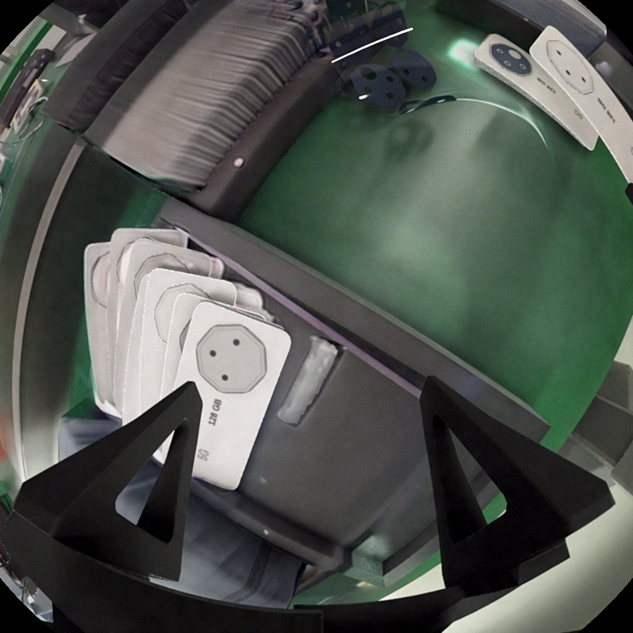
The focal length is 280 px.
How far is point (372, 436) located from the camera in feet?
0.655

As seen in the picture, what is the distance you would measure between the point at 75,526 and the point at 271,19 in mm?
308

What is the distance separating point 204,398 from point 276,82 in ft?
0.869

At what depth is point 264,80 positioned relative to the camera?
16.4 centimetres

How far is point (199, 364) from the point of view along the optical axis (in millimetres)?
200

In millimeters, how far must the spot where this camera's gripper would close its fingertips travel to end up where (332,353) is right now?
97

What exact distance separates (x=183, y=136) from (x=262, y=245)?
0.334 ft

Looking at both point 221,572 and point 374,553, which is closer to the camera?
point 221,572

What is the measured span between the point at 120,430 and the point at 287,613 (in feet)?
0.214

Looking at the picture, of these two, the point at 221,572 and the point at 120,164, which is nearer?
the point at 221,572

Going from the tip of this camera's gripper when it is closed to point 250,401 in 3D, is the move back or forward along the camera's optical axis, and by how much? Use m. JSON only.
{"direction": "forward", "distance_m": 0.104}

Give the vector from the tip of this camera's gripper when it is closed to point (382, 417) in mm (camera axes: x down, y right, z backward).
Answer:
(46, 52, -93)

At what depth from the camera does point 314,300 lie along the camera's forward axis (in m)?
0.182

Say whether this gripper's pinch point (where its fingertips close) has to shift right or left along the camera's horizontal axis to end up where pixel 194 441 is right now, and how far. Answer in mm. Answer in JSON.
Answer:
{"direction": "left", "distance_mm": 45}

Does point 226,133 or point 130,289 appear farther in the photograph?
point 130,289

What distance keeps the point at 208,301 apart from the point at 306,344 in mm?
79

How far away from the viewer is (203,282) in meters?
0.202

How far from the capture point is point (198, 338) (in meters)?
0.198

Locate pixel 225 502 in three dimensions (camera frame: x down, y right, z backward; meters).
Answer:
(0.168, -0.082, -0.208)

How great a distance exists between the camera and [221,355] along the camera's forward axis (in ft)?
0.657

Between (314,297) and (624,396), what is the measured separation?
0.954 m

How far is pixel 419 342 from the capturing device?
17.2 cm

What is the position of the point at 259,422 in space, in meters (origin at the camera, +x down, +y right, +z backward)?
(0.084, -0.045, -0.211)

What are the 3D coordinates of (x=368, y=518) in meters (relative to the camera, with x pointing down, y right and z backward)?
(0.180, 0.046, -0.205)

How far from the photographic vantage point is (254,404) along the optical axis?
20.9 centimetres
